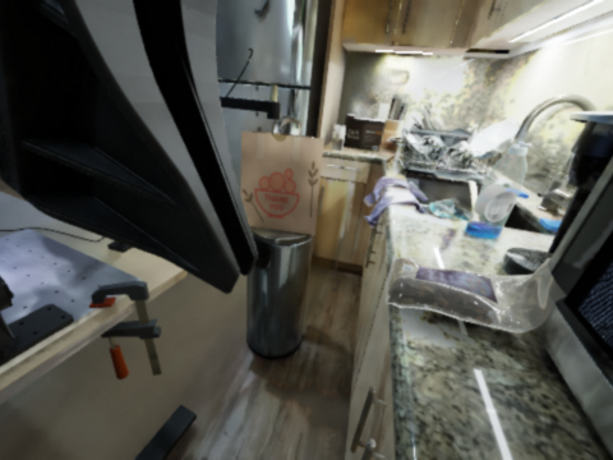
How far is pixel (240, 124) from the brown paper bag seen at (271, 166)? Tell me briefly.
~76.5 cm
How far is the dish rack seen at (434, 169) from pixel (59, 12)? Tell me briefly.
~155.5 cm
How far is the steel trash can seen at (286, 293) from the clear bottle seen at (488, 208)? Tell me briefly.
~76.0 cm
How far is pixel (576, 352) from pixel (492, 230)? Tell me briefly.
~45.7 cm
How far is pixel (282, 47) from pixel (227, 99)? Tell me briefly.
~97.4 cm
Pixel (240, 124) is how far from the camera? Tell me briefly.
I'd estimate 158.6 cm.
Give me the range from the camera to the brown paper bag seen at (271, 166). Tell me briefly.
Approximately 98.1 cm.
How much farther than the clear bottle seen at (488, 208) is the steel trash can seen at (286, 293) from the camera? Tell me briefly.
The steel trash can seen at (286, 293) is farther by 44.5 cm.
